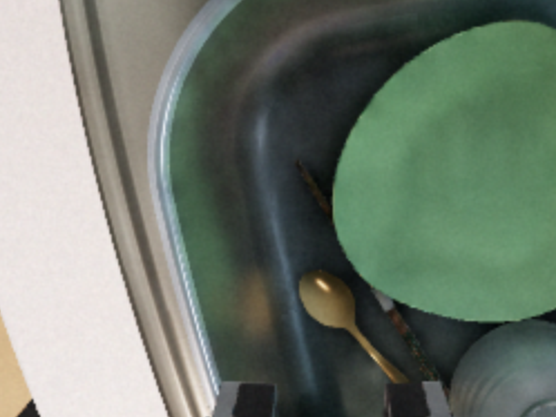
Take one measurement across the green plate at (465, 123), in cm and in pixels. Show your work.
Actual size ~ 22.8 cm
Edges: (474, 27), (474, 321)
Apparent size = 321 - 27 = 294 px
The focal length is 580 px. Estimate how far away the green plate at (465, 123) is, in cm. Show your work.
Depth = focal length * actual size / apparent size = 580 * 22.8 / 294 = 45.0 cm
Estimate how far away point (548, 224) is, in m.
0.445
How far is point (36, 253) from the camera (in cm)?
27.7
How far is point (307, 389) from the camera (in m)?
0.474
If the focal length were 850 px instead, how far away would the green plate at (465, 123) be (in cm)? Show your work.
Depth = focal length * actual size / apparent size = 850 * 22.8 / 294 = 65.9 cm
